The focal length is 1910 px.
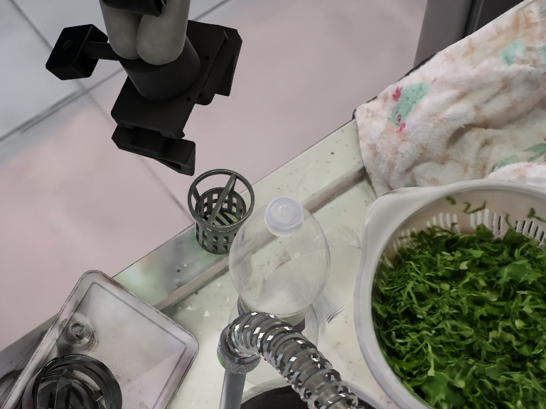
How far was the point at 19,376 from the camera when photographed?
163.9 centimetres

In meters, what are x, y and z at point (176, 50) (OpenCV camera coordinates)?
(-0.076, -0.121, 1.499)

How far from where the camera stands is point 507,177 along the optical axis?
5.609 ft

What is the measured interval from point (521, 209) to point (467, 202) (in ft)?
0.158

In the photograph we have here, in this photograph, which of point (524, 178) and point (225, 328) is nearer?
point (225, 328)

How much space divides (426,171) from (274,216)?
0.299 m

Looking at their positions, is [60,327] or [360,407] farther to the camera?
[60,327]

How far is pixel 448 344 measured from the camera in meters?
1.596

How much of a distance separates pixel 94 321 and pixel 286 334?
631 millimetres

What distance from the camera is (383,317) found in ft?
5.235

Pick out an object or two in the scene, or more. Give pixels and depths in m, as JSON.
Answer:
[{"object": "chrome tap", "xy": [257, 341], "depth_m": 1.089}, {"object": "white colander", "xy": [468, 216], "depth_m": 1.651}, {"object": "grey sink strainer basket", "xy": [212, 234], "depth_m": 1.694}]

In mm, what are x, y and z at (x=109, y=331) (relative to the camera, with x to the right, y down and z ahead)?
(-144, 112, 1683)

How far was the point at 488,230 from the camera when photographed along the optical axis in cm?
166.8

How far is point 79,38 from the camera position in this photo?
5.177 feet

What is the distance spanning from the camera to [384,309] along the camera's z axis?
1.597 metres

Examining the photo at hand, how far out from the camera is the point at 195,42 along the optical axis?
156.5 centimetres

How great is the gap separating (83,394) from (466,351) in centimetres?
33.4
